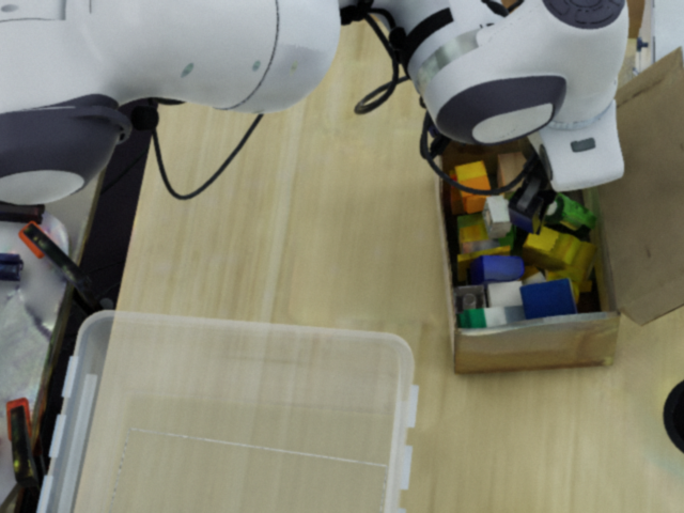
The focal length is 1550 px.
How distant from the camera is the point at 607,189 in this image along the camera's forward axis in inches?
60.19

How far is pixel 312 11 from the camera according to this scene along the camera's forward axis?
3.653 ft

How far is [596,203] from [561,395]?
0.197m

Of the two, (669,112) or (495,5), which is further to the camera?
(669,112)

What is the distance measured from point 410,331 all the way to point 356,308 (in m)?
0.063

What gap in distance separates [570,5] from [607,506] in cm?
52.5

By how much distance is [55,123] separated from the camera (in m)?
1.040

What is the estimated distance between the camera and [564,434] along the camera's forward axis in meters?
1.540

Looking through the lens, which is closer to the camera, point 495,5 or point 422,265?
point 495,5

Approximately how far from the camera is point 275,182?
169.3cm

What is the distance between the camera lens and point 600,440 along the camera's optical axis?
1.535 m

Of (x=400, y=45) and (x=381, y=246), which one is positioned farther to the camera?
(x=381, y=246)

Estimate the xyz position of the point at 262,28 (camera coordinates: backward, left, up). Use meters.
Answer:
(-1.077, 0.055, 0.158)

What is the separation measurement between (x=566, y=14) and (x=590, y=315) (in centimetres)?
35.7

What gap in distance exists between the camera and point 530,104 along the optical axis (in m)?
1.258

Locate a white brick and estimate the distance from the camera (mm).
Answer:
(491, 211), 1577 mm

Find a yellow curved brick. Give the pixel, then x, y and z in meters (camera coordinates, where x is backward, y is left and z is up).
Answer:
[542,251], at (-1.561, -0.202, 0.005)

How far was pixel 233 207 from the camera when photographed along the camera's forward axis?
1.682 meters

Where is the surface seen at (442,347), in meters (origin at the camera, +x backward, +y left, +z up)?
(-1.591, -0.104, -0.094)
